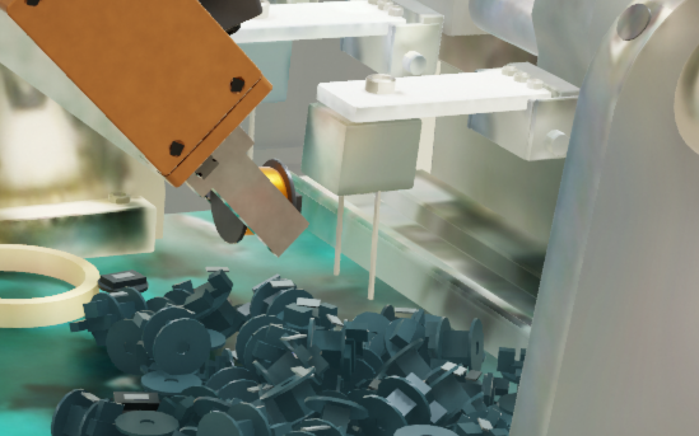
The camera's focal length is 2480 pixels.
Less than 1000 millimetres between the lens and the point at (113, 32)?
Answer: Yes.
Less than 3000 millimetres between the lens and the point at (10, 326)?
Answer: Yes.
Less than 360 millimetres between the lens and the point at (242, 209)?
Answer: No.
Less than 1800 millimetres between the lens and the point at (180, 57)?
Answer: Yes.
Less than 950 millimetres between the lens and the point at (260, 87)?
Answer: Yes.
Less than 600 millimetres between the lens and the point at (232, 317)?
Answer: No.
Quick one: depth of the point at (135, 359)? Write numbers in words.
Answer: One thousand three hundred ten millimetres.
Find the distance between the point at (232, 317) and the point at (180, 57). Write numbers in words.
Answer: Six hundred five millimetres.
